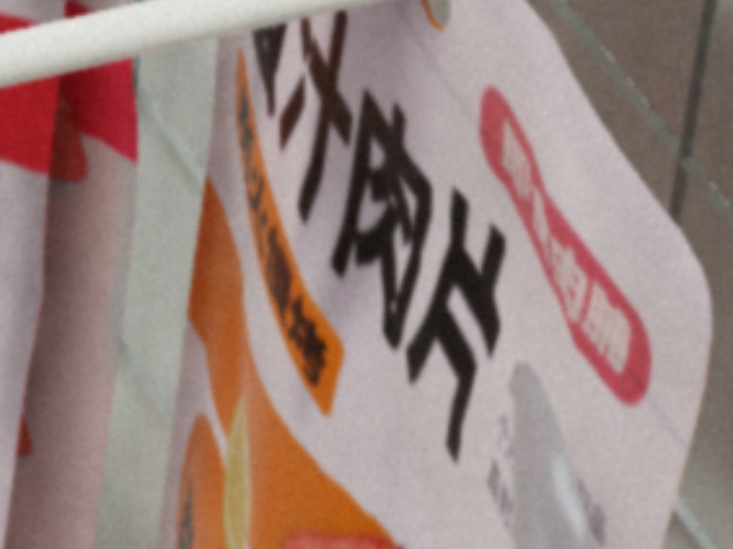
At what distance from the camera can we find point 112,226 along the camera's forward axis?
79.6 cm

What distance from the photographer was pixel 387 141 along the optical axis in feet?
2.35

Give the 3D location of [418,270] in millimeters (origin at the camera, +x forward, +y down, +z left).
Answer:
(717, 0, -6)

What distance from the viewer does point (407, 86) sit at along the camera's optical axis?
709 millimetres

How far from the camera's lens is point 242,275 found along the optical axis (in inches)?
30.67

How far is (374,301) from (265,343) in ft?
0.10

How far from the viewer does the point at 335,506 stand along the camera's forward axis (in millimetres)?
741

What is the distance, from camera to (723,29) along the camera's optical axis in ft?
2.79

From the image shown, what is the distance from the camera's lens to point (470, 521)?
0.71 m

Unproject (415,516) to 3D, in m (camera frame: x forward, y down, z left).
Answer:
(0.726, 0.027, -0.005)

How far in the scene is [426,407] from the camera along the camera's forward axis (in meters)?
0.72

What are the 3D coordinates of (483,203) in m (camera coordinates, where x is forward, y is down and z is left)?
(0.700, -0.008, -0.012)

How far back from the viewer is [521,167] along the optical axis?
687 mm

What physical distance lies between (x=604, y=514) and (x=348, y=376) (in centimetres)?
6.3
